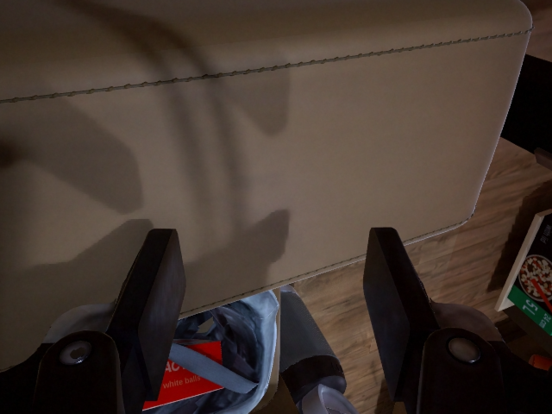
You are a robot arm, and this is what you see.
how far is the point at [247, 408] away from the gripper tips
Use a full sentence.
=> From the end effector fingertips to the point at [247, 408] it is 322 mm.
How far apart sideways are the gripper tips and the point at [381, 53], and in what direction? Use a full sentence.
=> To line the gripper up with the point at [381, 53], it needs to move 34 mm right.
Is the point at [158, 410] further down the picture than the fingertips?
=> Yes.
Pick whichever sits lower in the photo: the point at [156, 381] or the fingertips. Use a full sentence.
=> In the photo, the point at [156, 381] appears lower than the fingertips.
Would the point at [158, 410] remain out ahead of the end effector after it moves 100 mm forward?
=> yes
